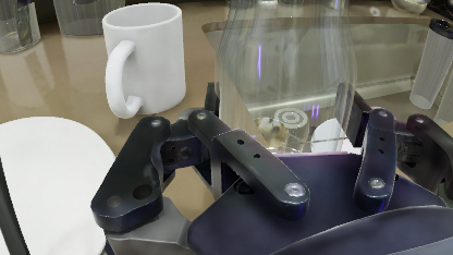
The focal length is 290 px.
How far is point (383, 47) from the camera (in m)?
0.71
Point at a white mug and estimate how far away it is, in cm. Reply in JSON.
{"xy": [157, 69], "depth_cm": 27.2}
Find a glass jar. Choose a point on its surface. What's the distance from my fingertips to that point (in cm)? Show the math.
Where the fingertips would meet: at (277, 92), depth ~ 17.5 cm
Glass jar: at (276, 28), depth ~ 10.9 cm
Forward = object depth - fingertip depth = 10.9 - 17.5 = -6.6 cm
Right of the fingertips ~ -1.1 cm
Down from the fingertips ~ -2.4 cm
Total distance = sqrt(forward**2 + right**2 + down**2) = sqrt((-6.6)**2 + (-1.1)**2 + (-2.4)**2) = 7.1 cm
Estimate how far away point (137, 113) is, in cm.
29.8
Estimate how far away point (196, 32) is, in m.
0.49
